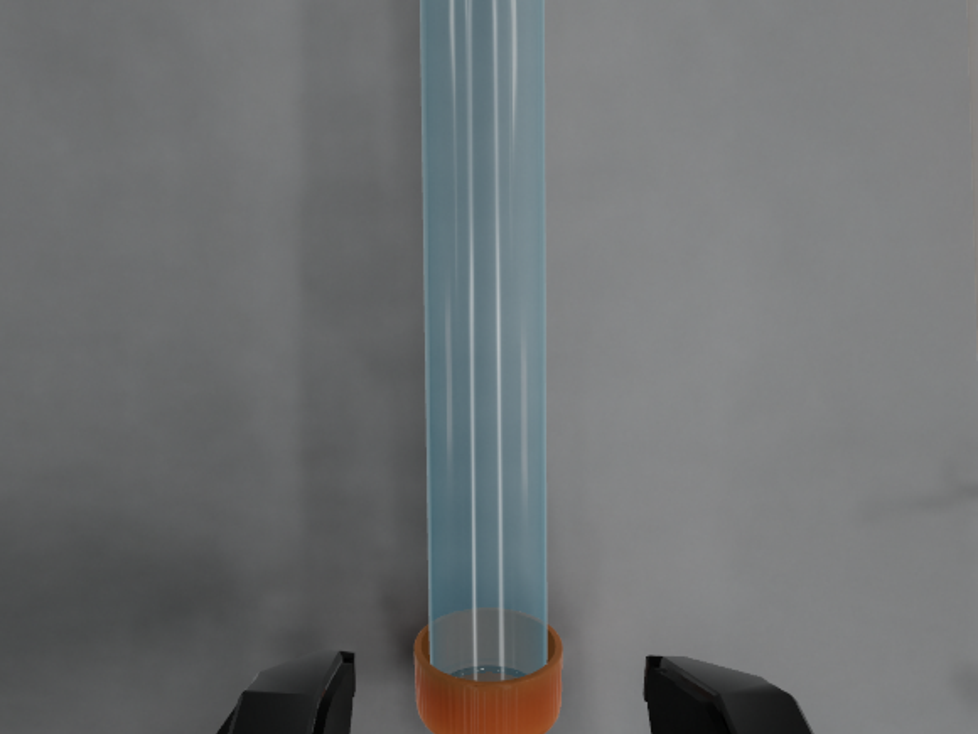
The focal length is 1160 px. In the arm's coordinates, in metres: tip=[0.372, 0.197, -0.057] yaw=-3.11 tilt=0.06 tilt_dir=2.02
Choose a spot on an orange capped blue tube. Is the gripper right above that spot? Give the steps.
Orange capped blue tube: pixel (462, 272)
Spot straight below the gripper: (482, 604)
Offset right in the picture ≈ -0.004 m
Offset up in the picture ≈ 0.044 m
Picture right, in the arm's axes = (cos(yaw), sin(yaw)) = (cos(-3.11), sin(-3.11)) = (-1.000, -0.032)
Picture up, in the arm's axes = (-sin(yaw), cos(yaw)) = (0.032, -1.000)
Move = offset right * picture right + offset up * picture up = -0.004 * (-1.000, -0.032) + 0.044 * (0.032, -1.000) = (0.005, -0.044) m
Goal = tip + move = (0.372, 0.197) + (0.005, -0.044) = (0.377, 0.153) m
Distance to move = sqrt(0.005^2 + (-0.044)^2) = 0.044 m
Lined up (within 0.02 m)? 0.044 >= 0.02, so no
